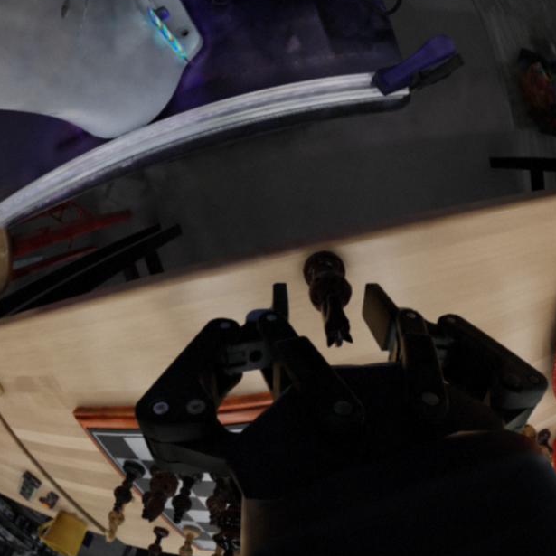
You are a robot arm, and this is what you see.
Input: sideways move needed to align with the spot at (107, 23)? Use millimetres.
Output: left 140
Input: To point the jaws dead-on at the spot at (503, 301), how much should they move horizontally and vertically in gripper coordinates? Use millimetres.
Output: right 178; down 28
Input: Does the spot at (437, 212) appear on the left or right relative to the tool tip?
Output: right
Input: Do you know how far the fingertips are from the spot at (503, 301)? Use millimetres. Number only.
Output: 184
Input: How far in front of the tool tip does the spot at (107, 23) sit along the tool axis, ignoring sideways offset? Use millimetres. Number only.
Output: 32
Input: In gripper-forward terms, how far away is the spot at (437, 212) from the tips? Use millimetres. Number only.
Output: 72
